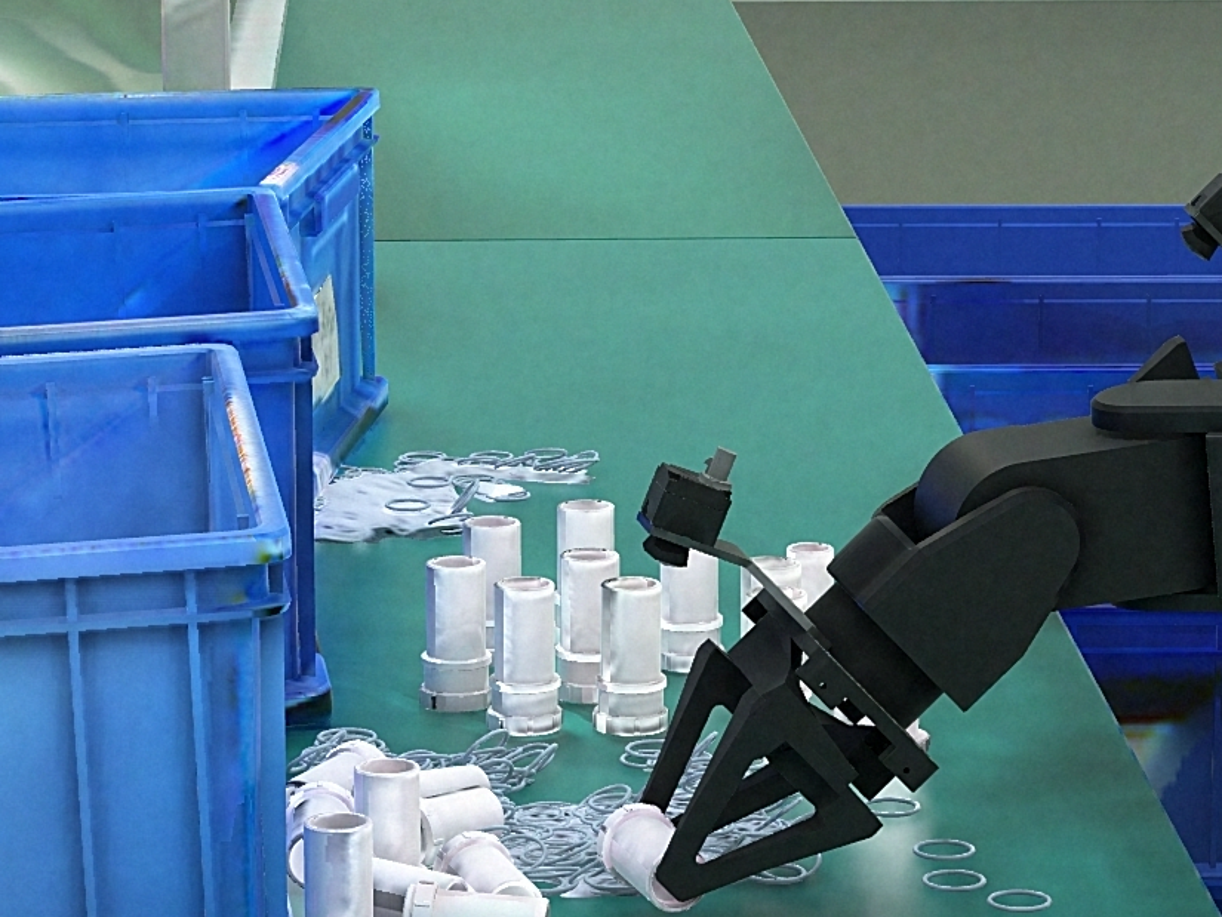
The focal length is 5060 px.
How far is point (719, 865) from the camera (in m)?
1.825
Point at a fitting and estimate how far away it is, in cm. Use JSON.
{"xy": [528, 668], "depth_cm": 211.0}
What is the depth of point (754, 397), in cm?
281.3
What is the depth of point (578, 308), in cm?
307.5
